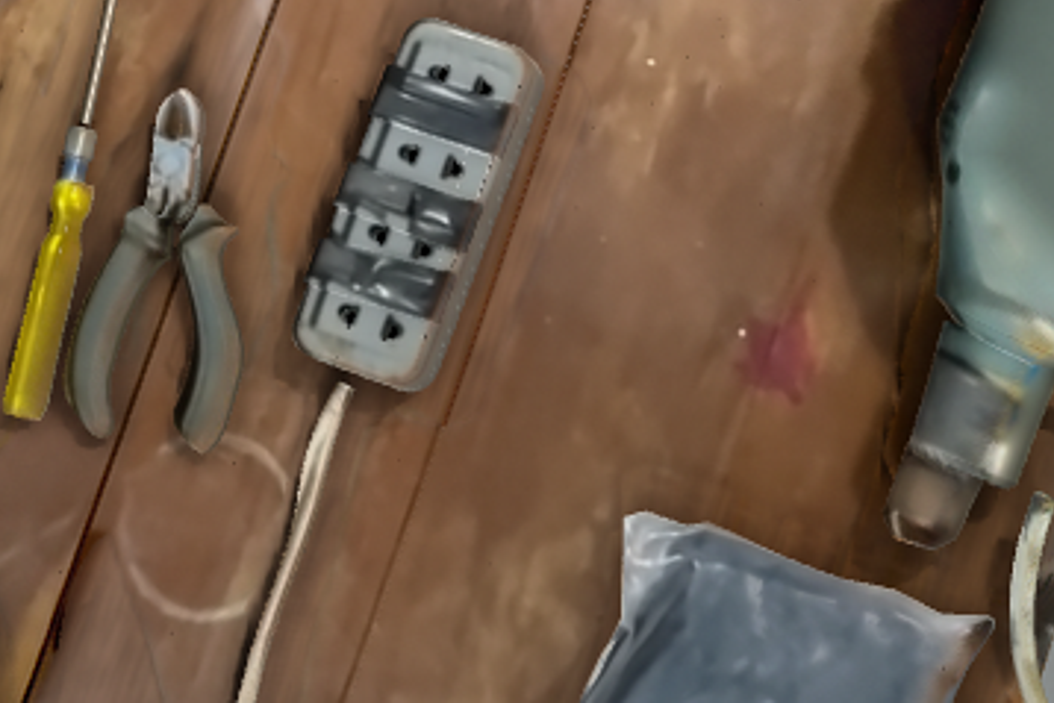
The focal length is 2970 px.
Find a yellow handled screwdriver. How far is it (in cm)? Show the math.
Pixel: (36, 366)
Endpoints: (22, 417), (90, 129)
Span in the image = sqrt((90 - 22)**2 + (417 - 129)**2) = 296 px
Actual span ~ 10.5 cm
Distance = focal length * actual span / span in the image = 2970 * 10.5 / 296 = 105.4 cm
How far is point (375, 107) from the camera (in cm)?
103.8
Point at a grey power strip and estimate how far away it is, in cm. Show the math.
Pixel: (448, 204)
Endpoints: (353, 373), (480, 35)
Span in the image = sqrt((480 - 353)**2 + (373 - 35)**2) = 361 px
Actual span ~ 12.5 cm
Distance = focal length * actual span / span in the image = 2970 * 12.5 / 361 = 102.8 cm
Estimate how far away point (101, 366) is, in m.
1.049
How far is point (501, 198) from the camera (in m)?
1.052
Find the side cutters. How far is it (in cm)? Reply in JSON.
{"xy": [142, 225], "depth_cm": 105.3}
